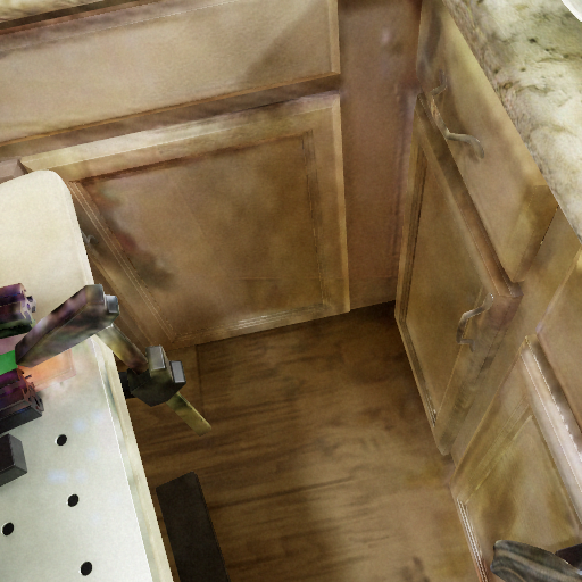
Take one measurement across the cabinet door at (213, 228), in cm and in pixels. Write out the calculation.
Real size ≈ 41.5 cm
Opposite edges: (88, 255), (344, 200)
Apparent size = √((344 - 88)² + (255 - 200)²) = 262 px
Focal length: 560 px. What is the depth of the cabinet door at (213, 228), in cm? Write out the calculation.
Depth = focal length · real size / apparent size = 560 · 41.5 / 262 = 88.7 cm
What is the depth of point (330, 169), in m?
0.830
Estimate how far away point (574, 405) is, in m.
0.439
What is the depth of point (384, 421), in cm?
119.7
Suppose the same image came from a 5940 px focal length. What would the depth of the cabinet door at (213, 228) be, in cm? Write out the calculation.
Depth = focal length · real size / apparent size = 5940 · 41.5 / 262 = 940.9 cm
